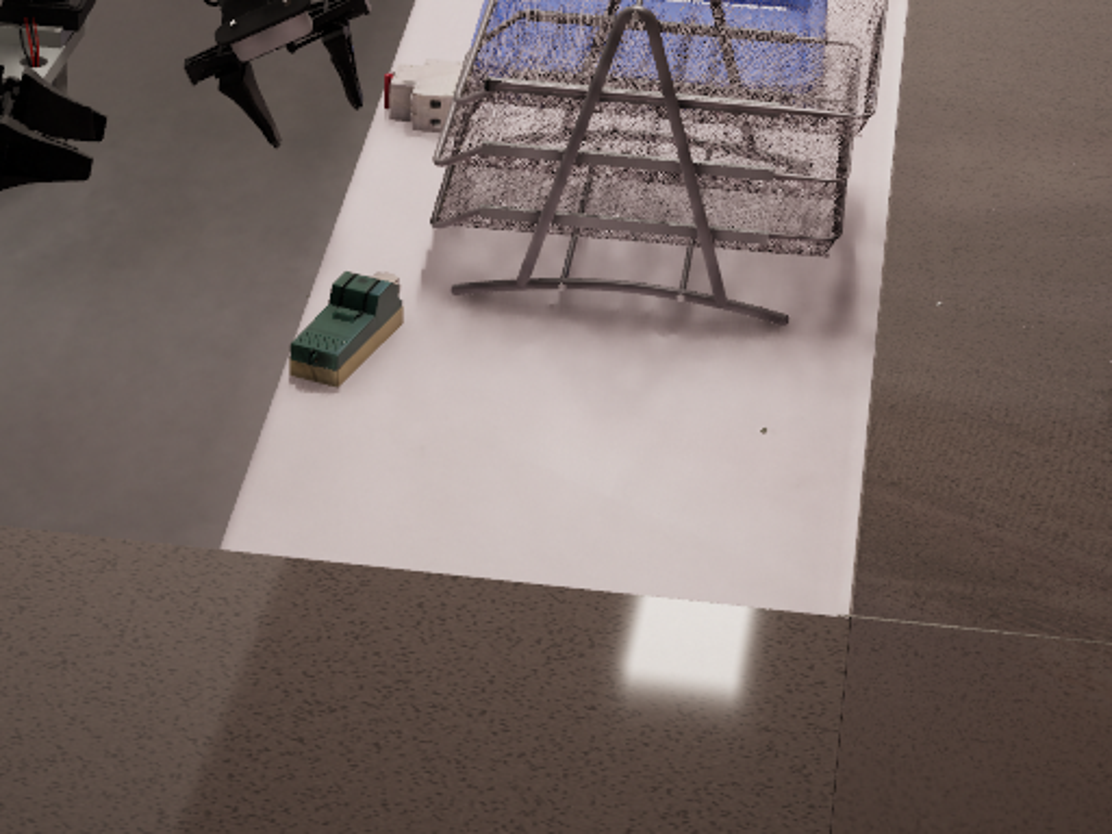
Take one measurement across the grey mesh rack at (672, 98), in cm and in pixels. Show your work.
Actual span ~ 33.9 cm
Opposite edges: (443, 126), (850, 164)
Apparent span = sqrt((850 - 443)**2 + (164 - 126)**2) = 409 px
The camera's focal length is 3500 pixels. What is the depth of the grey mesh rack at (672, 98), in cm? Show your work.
Distance from the camera = focal length * actual span / apparent span = 3500 * 33.9 / 409 = 290.1 cm
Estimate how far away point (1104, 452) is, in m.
2.50
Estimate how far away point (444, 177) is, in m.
2.95
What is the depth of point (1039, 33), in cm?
312.7
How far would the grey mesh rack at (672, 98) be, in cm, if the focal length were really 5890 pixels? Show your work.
Distance from the camera = focal length * actual span / apparent span = 5890 * 33.9 / 409 = 488.2 cm
